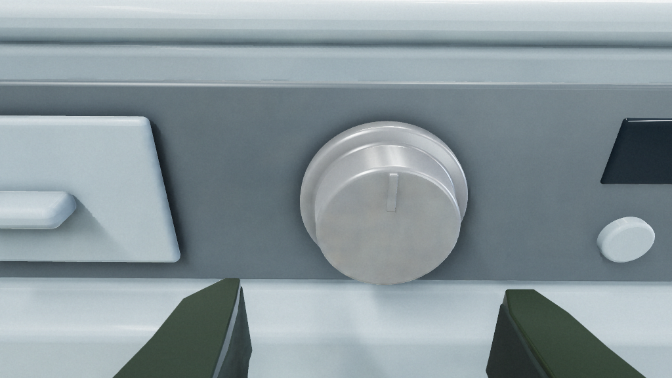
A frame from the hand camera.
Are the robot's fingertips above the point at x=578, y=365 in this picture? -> Yes.
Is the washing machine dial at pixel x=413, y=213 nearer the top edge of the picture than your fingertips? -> Yes.
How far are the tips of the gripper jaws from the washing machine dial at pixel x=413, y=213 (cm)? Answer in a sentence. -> Measured from the fingertips, the washing machine dial at pixel x=413, y=213 is 2.8 cm away.
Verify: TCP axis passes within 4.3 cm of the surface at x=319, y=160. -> Yes
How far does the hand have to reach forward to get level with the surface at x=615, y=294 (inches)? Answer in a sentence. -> For the fingertips to be even with the surface at x=615, y=294, the arm must advance 1.7 in.
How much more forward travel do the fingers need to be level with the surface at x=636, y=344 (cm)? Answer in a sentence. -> The forward distance from the fingertips along the gripper's axis to the surface at x=636, y=344 is 2.9 cm.
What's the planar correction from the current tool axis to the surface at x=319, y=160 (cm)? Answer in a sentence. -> The in-plane displacement from the gripper axis to the surface at x=319, y=160 amounts to 1.1 cm to the left and 2.1 cm up.
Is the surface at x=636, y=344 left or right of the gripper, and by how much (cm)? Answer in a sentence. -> Measured sideways from the fingers, the position of the surface at x=636, y=344 is 9.4 cm to the right.
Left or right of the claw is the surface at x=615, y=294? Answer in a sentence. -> To grasp the surface at x=615, y=294, the jaws have to slide right.
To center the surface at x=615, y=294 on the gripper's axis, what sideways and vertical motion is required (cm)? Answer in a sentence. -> To line the gripper up with the surface at x=615, y=294 in its own frame, it should move 9.3 cm to the right and 3.5 cm down.
